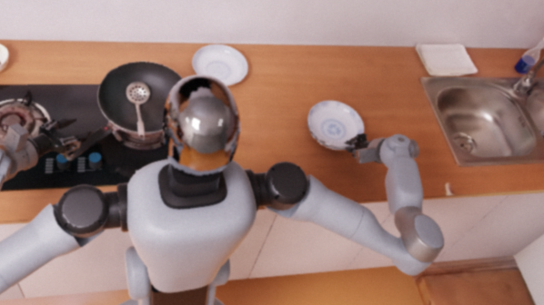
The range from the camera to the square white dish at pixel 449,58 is 2.26 meters.
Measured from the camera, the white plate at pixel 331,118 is 1.93 meters away.
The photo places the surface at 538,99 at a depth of 2.32 meters.
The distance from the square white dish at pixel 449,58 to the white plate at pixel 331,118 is 0.68 meters.
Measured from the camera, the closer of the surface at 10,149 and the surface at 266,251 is the surface at 10,149.
